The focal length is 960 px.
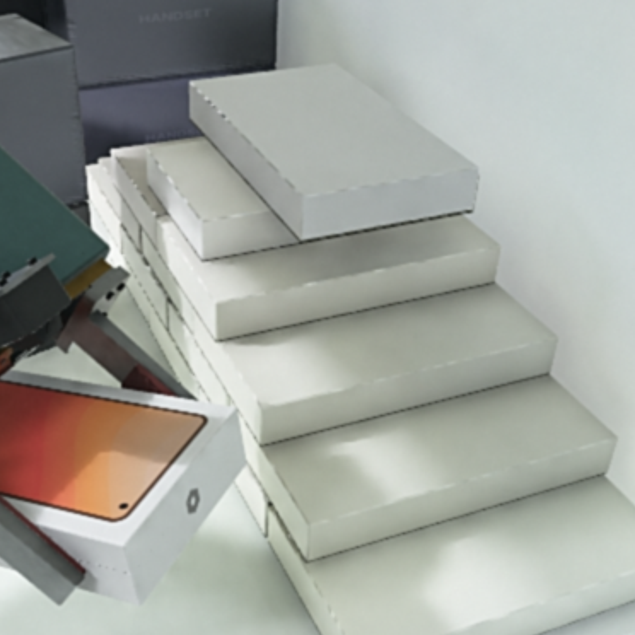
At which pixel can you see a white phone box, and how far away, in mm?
(229, 466), 367 mm

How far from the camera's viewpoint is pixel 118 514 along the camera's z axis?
1.046 ft

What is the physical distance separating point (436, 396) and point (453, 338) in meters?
0.034

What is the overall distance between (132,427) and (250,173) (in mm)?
234

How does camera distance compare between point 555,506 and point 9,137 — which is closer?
point 555,506

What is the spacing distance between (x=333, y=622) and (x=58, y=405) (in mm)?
160

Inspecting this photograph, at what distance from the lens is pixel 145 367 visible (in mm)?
384

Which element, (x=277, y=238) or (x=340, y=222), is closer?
(x=340, y=222)

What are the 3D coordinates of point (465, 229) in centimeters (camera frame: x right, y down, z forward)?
(8.8, -5.2, 58.7)

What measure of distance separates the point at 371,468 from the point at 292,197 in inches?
5.75

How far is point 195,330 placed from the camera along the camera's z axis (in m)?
0.557

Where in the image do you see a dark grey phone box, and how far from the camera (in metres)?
[174, 16], 0.773 metres

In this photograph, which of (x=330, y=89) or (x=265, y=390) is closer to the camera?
(x=265, y=390)

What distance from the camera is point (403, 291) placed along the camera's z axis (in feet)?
1.828

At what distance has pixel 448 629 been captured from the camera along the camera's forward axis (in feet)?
1.411

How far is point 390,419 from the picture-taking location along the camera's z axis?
0.513 metres

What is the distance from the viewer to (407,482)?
1.549 feet

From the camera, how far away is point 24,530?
31.4 centimetres

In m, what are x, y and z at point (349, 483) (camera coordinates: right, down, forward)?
(0.015, 0.081, 0.469)
